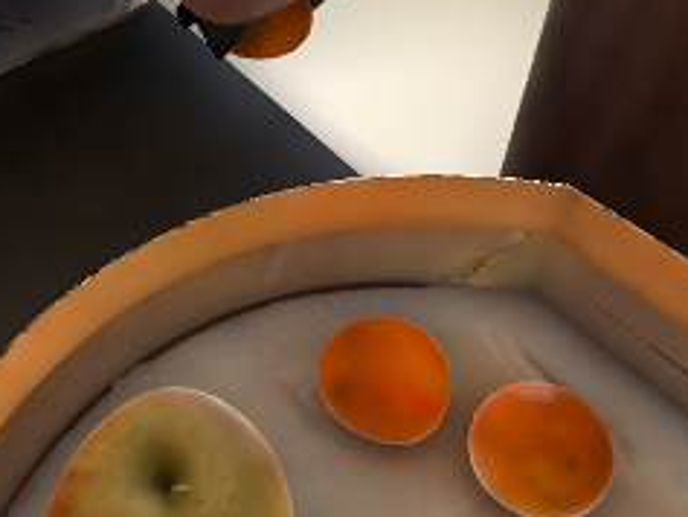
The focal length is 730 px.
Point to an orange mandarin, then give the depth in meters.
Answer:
(544,463), 0.264 meters

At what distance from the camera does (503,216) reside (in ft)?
1.03

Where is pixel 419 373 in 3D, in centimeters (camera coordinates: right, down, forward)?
(2.3, 3.9, 27.9)

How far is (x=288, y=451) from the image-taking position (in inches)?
11.46

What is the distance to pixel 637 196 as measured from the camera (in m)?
0.57

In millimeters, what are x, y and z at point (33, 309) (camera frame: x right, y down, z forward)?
(-149, 26, 335)

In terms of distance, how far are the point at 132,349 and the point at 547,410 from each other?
0.15 m

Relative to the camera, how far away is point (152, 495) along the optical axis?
0.22 meters

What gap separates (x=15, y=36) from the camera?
47.1 centimetres

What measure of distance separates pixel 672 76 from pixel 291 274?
0.30 metres

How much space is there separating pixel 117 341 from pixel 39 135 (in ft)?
0.63

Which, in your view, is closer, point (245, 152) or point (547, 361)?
point (547, 361)

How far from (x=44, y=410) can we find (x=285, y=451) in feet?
0.30

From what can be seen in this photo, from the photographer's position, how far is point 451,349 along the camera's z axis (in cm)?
32.7

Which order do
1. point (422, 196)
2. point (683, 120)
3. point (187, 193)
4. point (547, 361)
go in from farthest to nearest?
point (683, 120)
point (187, 193)
point (547, 361)
point (422, 196)

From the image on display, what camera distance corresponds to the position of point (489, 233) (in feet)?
1.06

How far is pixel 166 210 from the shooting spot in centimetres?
38.2
